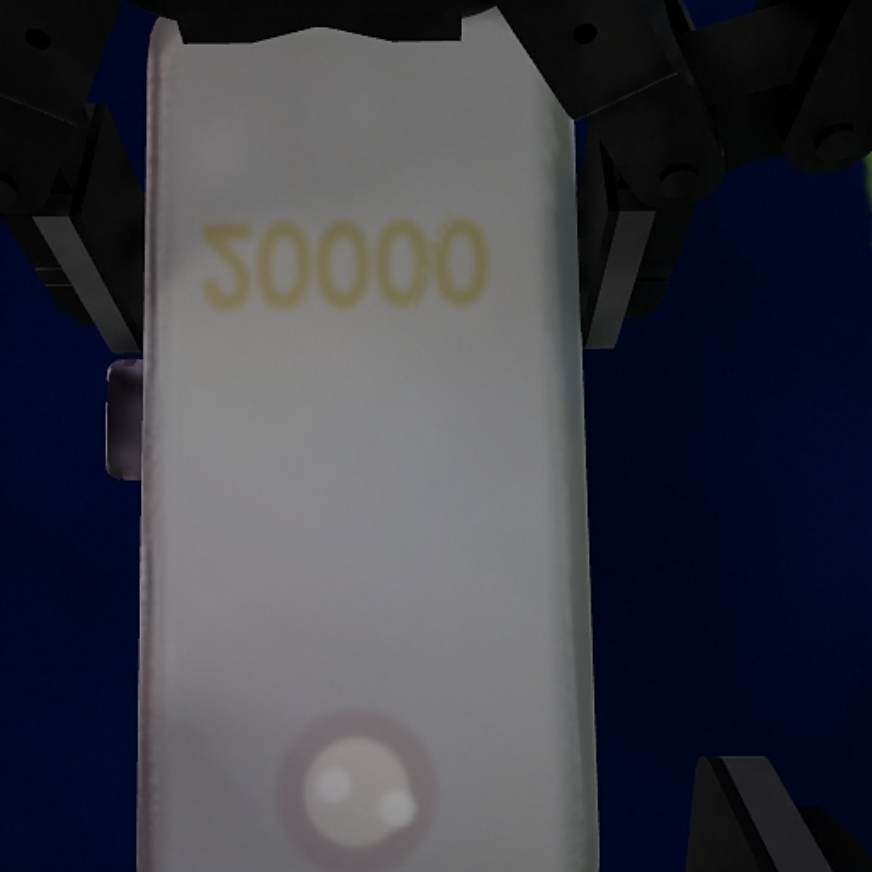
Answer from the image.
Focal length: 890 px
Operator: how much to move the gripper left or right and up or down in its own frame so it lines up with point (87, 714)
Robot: left by 9.9 cm / down by 9.4 cm
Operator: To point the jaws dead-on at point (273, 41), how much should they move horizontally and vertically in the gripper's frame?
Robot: left by 1.4 cm / up by 9.4 cm
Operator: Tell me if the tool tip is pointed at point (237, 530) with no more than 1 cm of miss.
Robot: no
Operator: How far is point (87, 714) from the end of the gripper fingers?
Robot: 20.9 cm
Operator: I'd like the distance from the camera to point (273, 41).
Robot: 14.7 cm
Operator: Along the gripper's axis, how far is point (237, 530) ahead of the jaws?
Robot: 3.6 cm
